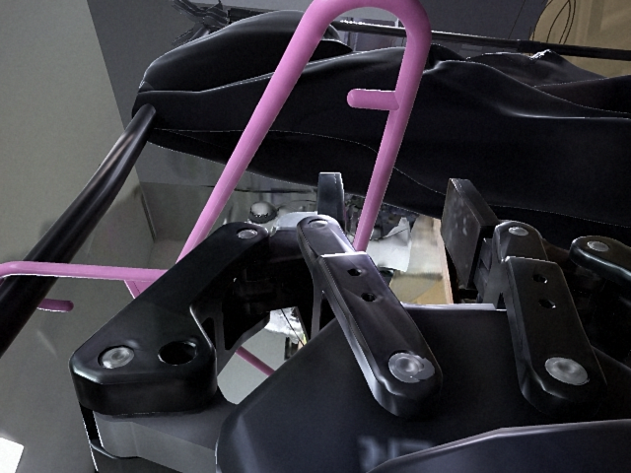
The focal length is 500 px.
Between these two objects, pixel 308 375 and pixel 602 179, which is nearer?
pixel 308 375

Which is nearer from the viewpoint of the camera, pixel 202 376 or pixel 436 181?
pixel 202 376

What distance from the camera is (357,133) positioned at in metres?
0.521

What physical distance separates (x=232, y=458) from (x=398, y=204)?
53.4 cm

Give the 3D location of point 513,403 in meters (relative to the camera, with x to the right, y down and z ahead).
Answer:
(0.033, 0.028, 0.083)

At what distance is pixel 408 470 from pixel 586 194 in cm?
54.5

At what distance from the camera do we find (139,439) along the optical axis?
0.283ft

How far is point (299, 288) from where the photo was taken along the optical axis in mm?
132

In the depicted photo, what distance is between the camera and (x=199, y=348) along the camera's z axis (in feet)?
0.288

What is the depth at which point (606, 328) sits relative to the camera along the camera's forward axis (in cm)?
13.4

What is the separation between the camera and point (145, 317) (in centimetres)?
9.5

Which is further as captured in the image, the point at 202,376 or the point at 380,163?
the point at 380,163

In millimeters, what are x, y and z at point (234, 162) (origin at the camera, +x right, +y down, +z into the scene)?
(-30, -27, 184)

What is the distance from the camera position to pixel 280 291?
0.131 metres

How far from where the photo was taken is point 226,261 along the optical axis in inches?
4.47

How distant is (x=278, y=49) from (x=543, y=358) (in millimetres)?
538

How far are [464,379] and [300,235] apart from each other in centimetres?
5.5
